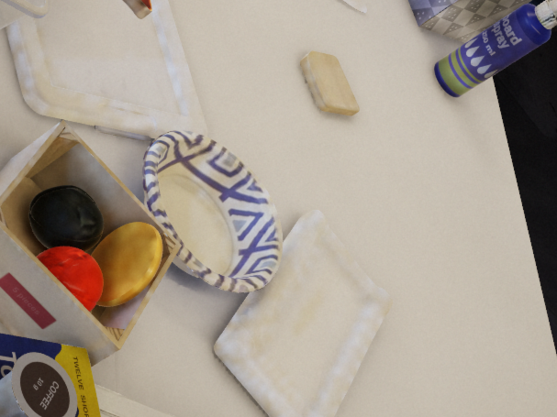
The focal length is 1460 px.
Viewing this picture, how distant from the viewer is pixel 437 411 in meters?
1.382

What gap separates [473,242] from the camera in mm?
1595

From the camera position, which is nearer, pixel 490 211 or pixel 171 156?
pixel 171 156

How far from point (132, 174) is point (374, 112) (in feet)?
1.412

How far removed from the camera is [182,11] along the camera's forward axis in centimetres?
138.3

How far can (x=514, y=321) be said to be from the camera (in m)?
1.579

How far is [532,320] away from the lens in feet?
5.287

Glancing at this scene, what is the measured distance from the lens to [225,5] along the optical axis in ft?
4.747

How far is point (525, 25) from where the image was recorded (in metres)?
1.645

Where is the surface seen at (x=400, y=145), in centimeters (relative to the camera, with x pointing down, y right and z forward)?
(-6.8, 13.2, 157.8)

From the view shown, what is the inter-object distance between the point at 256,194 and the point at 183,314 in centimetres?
14.3

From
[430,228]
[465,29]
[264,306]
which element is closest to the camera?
[264,306]

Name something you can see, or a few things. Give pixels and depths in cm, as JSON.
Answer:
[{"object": "blue spray bottle", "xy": [472, 69], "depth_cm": 169.0}, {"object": "patterned bowl", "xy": [228, 200], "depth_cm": 126.5}, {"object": "coffee pod", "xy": [46, 392], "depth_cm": 89.6}]

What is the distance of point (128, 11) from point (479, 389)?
51.2 centimetres

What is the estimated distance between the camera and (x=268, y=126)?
4.594 feet

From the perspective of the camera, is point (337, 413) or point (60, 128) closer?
point (60, 128)

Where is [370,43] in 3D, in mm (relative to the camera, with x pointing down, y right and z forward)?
(-185, 103, 1639)

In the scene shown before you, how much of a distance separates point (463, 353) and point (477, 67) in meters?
0.381
